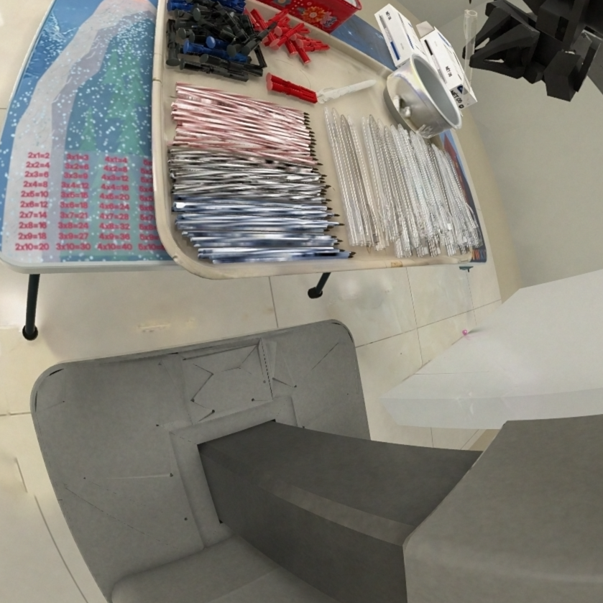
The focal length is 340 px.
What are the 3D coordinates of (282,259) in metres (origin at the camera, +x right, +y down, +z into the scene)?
(-0.012, -0.027, 0.214)

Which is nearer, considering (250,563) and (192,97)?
(192,97)

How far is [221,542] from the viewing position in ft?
1.200

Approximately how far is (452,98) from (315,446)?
0.472 meters

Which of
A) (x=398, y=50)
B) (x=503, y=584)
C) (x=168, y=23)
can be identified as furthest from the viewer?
(x=398, y=50)

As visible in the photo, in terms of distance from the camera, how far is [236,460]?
1.049 ft

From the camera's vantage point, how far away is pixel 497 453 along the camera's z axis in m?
0.185

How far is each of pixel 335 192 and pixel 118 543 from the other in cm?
45.3

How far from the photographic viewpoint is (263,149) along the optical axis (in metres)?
0.219

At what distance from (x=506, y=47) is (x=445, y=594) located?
1.402 feet

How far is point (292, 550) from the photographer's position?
244 mm

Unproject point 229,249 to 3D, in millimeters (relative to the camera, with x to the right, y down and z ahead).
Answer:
(-42, -30, 191)

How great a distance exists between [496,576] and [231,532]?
396mm

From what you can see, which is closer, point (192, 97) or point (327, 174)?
point (192, 97)

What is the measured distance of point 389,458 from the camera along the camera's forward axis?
262mm

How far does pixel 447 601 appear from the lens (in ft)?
0.352

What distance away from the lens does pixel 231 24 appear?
7.44 inches
